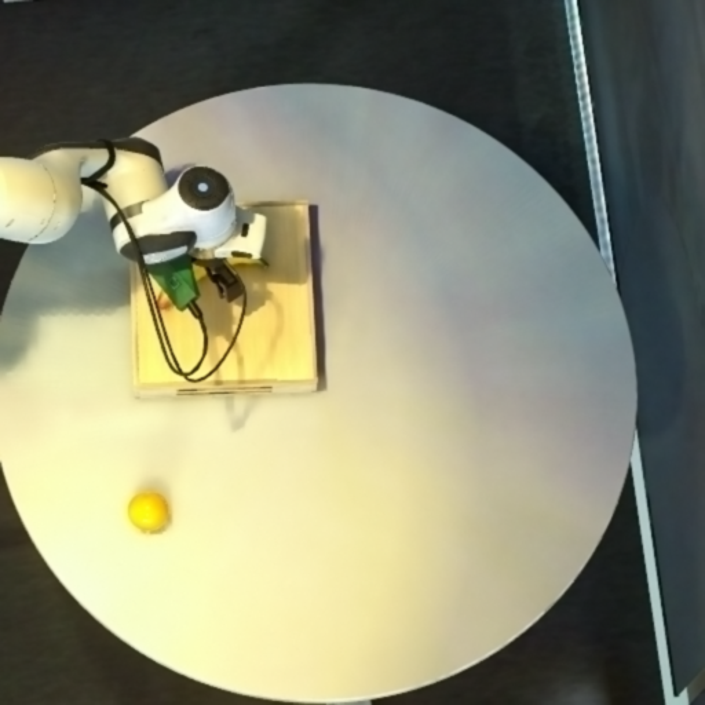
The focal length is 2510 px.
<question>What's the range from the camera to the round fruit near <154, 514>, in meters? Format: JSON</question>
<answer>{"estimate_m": 3.76}</answer>
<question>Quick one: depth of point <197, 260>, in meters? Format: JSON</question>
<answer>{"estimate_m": 3.68}</answer>
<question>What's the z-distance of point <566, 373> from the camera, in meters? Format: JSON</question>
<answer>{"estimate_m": 3.92}</answer>
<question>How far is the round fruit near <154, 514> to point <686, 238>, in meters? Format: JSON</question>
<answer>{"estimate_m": 1.01}</answer>
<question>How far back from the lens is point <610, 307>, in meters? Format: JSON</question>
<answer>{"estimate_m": 3.96}</answer>
